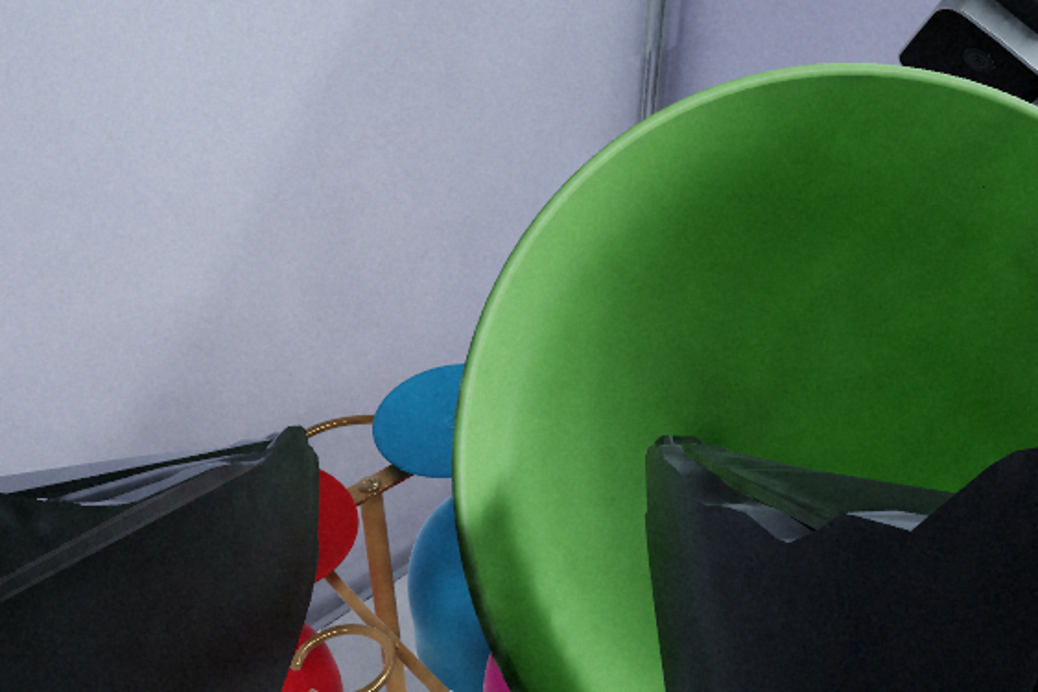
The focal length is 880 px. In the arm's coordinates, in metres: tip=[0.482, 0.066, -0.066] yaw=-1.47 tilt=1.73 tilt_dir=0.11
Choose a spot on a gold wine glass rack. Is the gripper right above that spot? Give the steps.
Gold wine glass rack: pixel (391, 652)
Where the gripper would land: (480, 458)
Offset right in the image ≈ -0.043 m
Offset up in the image ≈ 0.135 m (measured in the arm's xy plane; from this camera angle, the point appears below the landing spot)
Image right, in the arm's axes = (cos(yaw), sin(yaw)) = (cos(-1.47), sin(-1.47)) = (0.101, -0.995)
Image up, in the arm's axes = (-sin(yaw), cos(yaw)) = (0.995, 0.101)
Move = offset right × image right + offset up × image up = -0.043 × (0.101, -0.995) + 0.135 × (0.995, 0.101) = (0.130, 0.056) m
Target = tip + move = (0.482, 0.066) + (0.130, 0.056) = (0.612, 0.122) m
Length of the move = √(0.130² + 0.056²) = 0.142 m
Lined up (within 0.02 m)? 0.142 ≥ 0.02, so no
